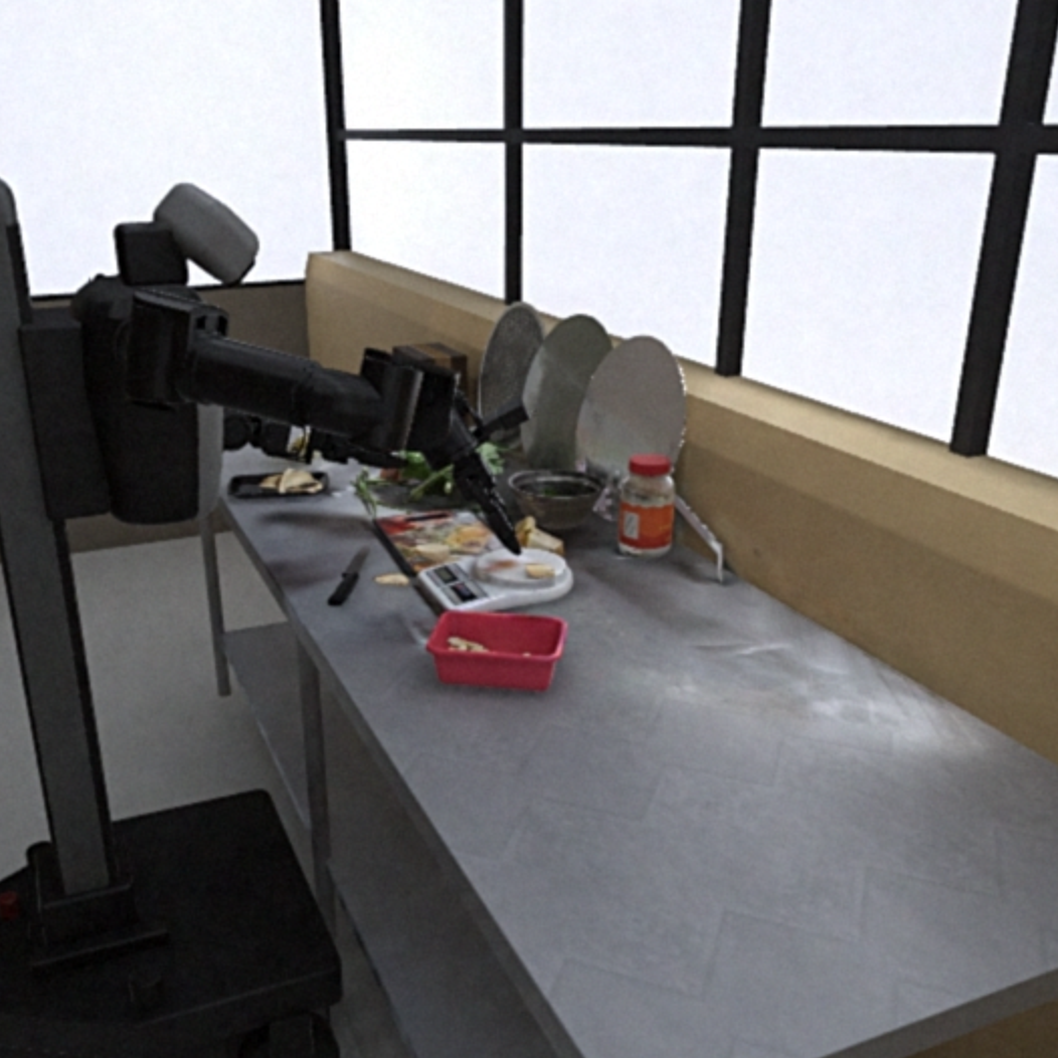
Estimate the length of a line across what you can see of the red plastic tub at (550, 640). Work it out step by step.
Real size ≈ 18.7 cm
Edge pixels: (426, 644), (561, 655)
Apparent size = sqrt((561 - 426)^2 + (655 - 644)^2) = 135 px
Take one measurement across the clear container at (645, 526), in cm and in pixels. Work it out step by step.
Real size ≈ 14.8 cm
Edge pixels: (644, 558), (648, 477)
Apparent size = sqrt((648 - 644)^2 + (558 - 477)^2) = 81 px
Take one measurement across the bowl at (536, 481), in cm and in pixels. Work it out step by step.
Real size ≈ 15.1 cm
Edge pixels: (516, 498), (596, 498)
Apparent size = 596 - 516 = 80 px
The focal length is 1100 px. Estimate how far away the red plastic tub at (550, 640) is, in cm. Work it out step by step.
Depth = focal length * real size / apparent size = 1100 * 18.7 / 135 = 152.4 cm
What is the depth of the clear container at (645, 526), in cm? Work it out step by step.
Depth = focal length * real size / apparent size = 1100 * 14.8 / 81 = 201.0 cm
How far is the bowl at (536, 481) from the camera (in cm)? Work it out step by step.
Depth = focal length * real size / apparent size = 1100 * 15.1 / 80 = 207.6 cm
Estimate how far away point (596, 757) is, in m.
1.355
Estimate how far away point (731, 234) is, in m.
2.014
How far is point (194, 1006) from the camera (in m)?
1.716
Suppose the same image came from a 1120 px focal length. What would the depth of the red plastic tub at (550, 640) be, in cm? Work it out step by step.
Depth = focal length * real size / apparent size = 1120 * 18.7 / 135 = 155.1 cm
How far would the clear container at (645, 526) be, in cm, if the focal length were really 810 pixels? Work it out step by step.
Depth = focal length * real size / apparent size = 810 * 14.8 / 81 = 148.0 cm
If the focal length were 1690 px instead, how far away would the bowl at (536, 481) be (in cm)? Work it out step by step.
Depth = focal length * real size / apparent size = 1690 * 15.1 / 80 = 319.0 cm
